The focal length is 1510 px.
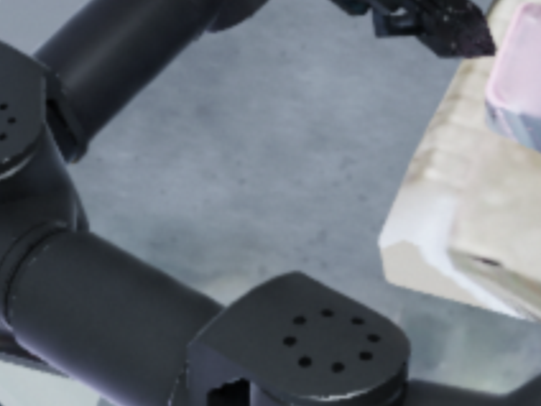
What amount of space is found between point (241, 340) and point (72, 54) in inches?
12.88

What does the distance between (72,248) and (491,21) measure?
22.74 inches

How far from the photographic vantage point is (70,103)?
1.062 m

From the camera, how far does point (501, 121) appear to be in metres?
1.301

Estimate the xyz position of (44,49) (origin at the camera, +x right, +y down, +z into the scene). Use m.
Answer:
(-0.161, -0.110, 1.081)

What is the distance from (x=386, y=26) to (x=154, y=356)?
47.1 centimetres

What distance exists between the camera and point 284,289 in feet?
2.834

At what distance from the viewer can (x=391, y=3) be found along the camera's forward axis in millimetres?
1238

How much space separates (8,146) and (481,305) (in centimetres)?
55.1

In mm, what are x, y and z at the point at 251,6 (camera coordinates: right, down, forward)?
(-15, -151, 1151)

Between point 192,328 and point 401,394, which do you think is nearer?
point 401,394

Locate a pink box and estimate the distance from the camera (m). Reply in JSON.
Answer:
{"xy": [534, 139], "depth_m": 1.299}

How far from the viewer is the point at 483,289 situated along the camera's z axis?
1331 millimetres

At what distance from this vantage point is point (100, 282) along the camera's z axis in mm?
927

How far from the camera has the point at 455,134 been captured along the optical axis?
133.5 cm

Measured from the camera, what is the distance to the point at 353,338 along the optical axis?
2.716 ft
